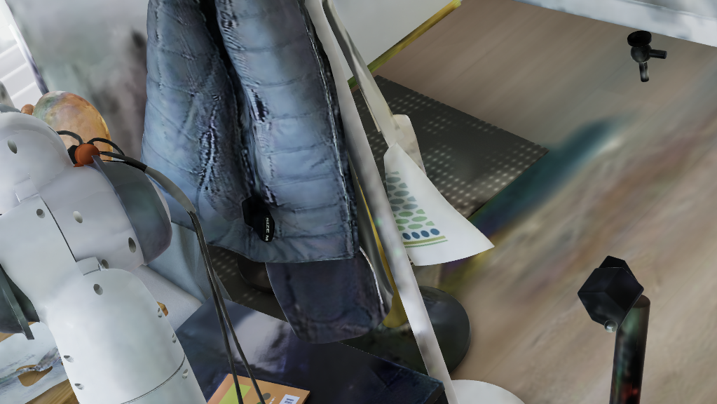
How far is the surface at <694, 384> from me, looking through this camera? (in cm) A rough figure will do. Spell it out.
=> two hundred sixty-two centimetres
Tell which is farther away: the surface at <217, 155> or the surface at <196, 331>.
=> the surface at <196, 331>
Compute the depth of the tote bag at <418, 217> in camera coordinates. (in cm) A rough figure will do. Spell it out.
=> two hundred twenty-four centimetres
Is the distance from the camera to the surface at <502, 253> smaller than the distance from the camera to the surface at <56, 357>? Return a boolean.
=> false
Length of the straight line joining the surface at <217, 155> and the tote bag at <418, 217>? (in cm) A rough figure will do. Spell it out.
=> forty-two centimetres
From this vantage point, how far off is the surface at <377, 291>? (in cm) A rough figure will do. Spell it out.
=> two hundred twenty-four centimetres
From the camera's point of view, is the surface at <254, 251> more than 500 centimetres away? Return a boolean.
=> false
